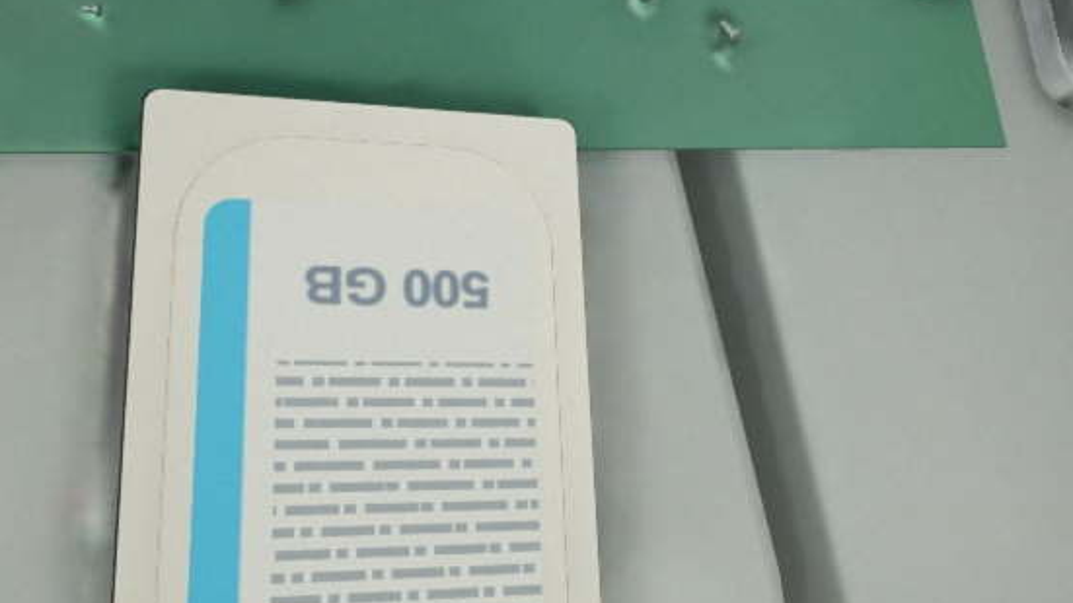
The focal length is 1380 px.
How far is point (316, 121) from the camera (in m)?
0.317
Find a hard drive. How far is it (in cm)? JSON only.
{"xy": [370, 442], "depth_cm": 29.5}
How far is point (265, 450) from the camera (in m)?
0.287
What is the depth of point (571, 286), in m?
0.325
